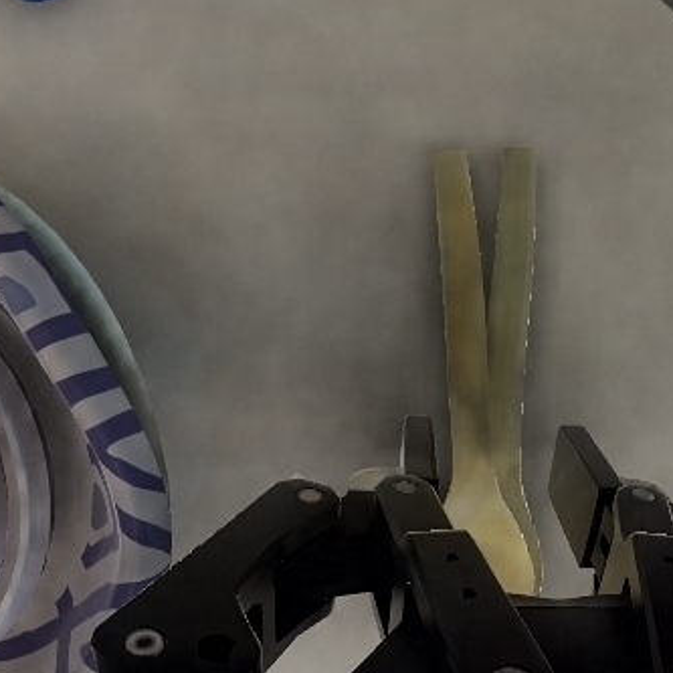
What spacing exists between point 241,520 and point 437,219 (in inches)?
4.15

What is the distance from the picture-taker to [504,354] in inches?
6.86

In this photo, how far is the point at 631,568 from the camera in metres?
0.094

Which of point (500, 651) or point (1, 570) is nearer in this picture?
point (500, 651)

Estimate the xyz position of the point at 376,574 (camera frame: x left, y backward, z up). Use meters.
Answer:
(-0.008, -0.120, -0.047)

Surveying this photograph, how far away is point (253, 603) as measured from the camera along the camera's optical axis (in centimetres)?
9.6

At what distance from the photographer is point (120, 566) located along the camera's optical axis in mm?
119

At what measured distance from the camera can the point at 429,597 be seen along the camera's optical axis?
0.084m

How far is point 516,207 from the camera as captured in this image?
0.177 m

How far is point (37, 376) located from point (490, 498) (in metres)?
0.126

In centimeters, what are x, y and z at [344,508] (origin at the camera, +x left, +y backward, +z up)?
(-0.1, -12.4, -3.4)

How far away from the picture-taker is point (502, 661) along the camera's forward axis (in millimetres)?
71

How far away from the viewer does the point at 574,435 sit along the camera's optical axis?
154 mm

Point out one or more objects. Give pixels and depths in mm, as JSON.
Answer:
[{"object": "cream spoon", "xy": [514, 322], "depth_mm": 174}]

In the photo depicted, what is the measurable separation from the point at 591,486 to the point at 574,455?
15mm

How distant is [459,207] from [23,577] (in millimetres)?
147
